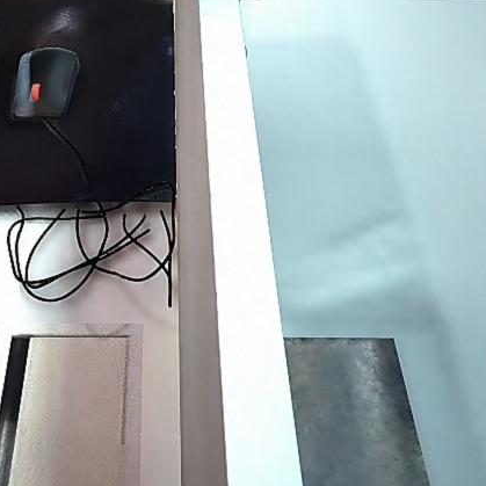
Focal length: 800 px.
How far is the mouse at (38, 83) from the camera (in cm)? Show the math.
Physical span ≈ 5.8 cm
Opposite edges: (17, 80), (72, 89)
Span in the image = sqrt((72 - 17)^2 + (89 - 80)^2) = 56 px
Distance from the camera = focal length * physical span / span in the image = 800 * 5.8 / 56 = 82.9 cm
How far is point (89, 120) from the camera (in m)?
0.796
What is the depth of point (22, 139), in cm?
77.8
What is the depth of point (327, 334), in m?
0.632
